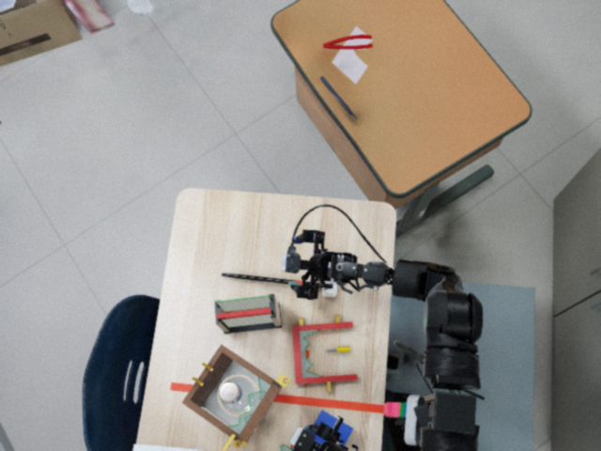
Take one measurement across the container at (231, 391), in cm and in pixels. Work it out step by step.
Real span ~ 4.9 cm
Edges: (219, 397), (240, 387)
Span in the image = sqrt((240 - 219)**2 + (397 - 387)**2) = 23 px
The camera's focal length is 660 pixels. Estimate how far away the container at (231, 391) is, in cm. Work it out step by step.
Distance from the camera = focal length * real span / span in the image = 660 * 4.9 / 23 = 140.6 cm
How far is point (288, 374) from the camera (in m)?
1.662
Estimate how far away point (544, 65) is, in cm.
268.8
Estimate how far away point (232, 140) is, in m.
2.661
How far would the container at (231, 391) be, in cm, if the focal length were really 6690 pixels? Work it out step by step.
Distance from the camera = focal length * real span / span in the image = 6690 * 4.9 / 23 = 1425.3 cm
